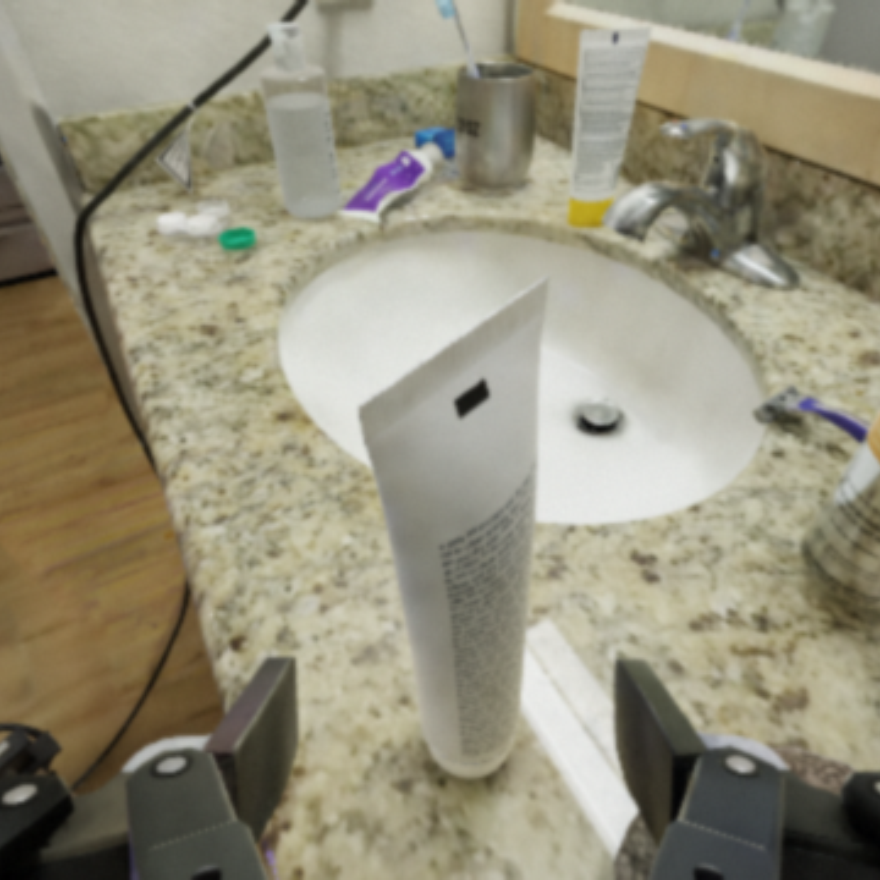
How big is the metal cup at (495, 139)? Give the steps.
Real span: about 13.2 cm
Edge pixels: (495, 61), (495, 190)
Span in pixels = 190 - 61 = 129 px
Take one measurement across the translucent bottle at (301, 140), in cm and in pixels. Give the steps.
Real span: about 5.5 cm
Edge pixels: (273, 146), (332, 135)
Span in pixels = sqrt((332 - 273)^2 + (146 - 135)^2) = 60 px
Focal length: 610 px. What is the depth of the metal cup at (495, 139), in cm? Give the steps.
Distance = focal length * real span / span in pixels = 610 * 13.2 / 129 = 62.4 cm
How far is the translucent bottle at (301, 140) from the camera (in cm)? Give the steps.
Distance = focal length * real span / span in pixels = 610 * 5.5 / 60 = 55.9 cm
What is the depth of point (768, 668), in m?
0.272
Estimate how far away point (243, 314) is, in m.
0.491
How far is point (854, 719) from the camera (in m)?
0.256
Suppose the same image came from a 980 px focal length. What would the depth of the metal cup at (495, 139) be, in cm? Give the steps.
Distance = focal length * real span / span in pixels = 980 * 13.2 / 129 = 100.3 cm
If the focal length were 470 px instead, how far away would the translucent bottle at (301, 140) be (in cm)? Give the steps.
Distance = focal length * real span / span in pixels = 470 * 5.5 / 60 = 43.1 cm
